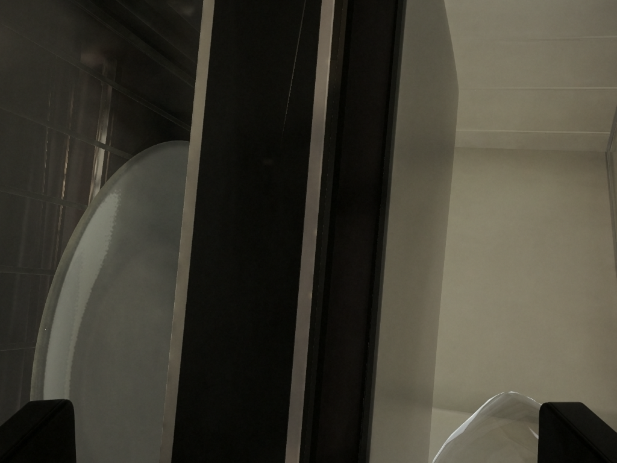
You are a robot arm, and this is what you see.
(1) Looking down from my wrist, is the point at (x=404, y=87) off to my left? (yes/no)
Solution: No.
(2) Distance from the jaw tips to the point at (x=390, y=52) along the approach axis? Answer in a sentence.
Solution: Projected onto the approach axis, the distance from the fingertips to the point at (x=390, y=52) comes to 4.0 cm.
(3) Does the point at (x=390, y=52) lie on the left-hand or right-hand side of the gripper? Answer in a sentence.
Solution: Aligning the TCP with the point at (x=390, y=52) requires a shift to the right.
(4) Check the wrist cam and decide if the hand goes up or down to aim at the point at (x=345, y=40). Answer in a sentence.
Solution: Going by the hand-eye camera, the hand must shift toward the point at (x=345, y=40) up.
(5) Advance the TCP 2 cm along its approach direction: would it remain short of the point at (x=404, y=87)? (yes/no)
Solution: Yes.
(6) Advance the TCP 2.6 cm along its approach direction: would it remain short of the point at (x=345, y=40)? (yes/no)
Solution: No.
